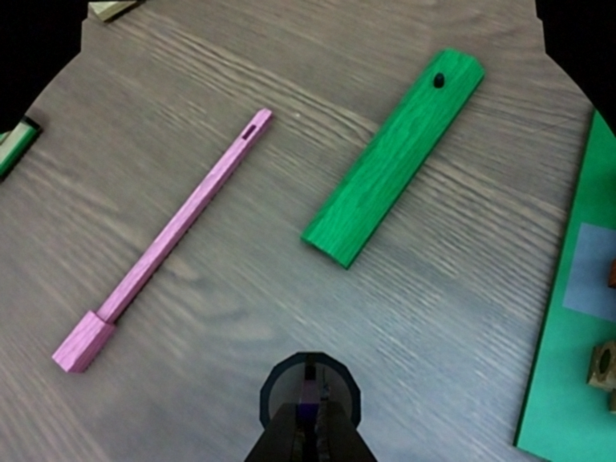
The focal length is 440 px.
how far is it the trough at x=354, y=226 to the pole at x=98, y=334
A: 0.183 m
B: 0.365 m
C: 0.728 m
A: 0.183 m
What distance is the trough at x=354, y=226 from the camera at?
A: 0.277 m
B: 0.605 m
A: 0.277 m
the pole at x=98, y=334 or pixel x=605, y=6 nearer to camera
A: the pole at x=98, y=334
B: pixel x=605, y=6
B: pixel x=605, y=6
